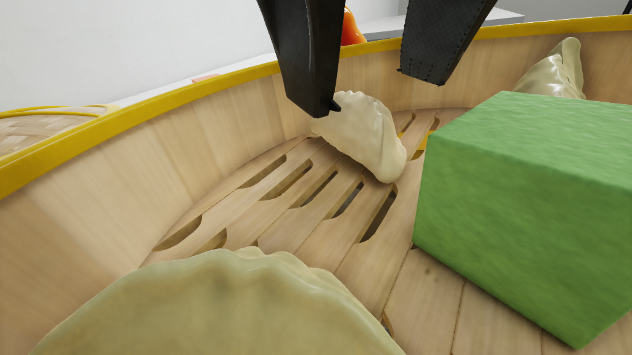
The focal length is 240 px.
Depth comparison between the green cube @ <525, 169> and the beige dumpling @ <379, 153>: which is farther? The beige dumpling.
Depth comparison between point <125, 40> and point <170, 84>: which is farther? Point <170, 84>.
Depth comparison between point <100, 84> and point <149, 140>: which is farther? Point <100, 84>.
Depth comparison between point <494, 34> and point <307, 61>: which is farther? Point <494, 34>.
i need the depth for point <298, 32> 6.1cm.
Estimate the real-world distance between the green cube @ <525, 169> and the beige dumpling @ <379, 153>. 5.1cm.
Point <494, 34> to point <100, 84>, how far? 56.3cm.
